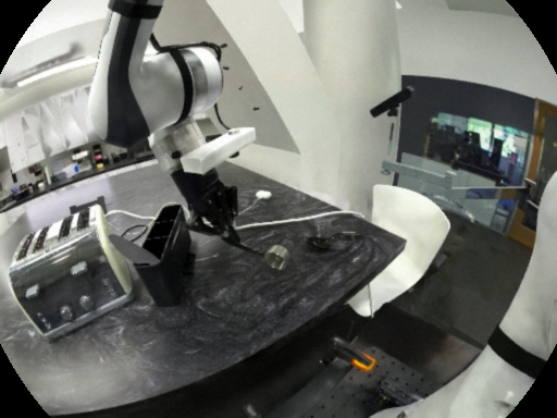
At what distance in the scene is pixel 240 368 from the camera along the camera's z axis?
0.279 metres

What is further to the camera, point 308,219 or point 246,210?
point 246,210

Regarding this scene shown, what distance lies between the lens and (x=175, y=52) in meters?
0.173

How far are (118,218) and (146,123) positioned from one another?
29.89 inches

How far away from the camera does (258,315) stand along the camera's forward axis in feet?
1.168

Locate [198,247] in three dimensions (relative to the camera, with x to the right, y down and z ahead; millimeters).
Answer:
(-218, 105, 547)

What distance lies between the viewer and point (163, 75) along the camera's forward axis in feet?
0.548

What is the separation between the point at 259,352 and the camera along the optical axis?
0.946 ft

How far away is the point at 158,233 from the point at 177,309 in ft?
0.644

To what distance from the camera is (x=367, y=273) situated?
1.447 feet

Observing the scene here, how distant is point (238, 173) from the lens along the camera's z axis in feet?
3.844

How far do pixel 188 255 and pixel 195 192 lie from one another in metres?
0.256

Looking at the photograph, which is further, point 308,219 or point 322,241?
point 308,219

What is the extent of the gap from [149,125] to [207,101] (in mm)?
85

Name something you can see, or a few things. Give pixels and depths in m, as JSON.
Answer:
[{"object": "black utensil holder", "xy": [173, 235], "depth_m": 0.417}, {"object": "measuring scoop", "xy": [277, 256], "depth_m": 0.404}]

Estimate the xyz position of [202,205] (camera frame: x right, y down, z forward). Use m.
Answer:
(-0.125, -0.006, 0.337)

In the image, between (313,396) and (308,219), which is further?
(308,219)

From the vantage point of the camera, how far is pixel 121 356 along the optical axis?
236 mm
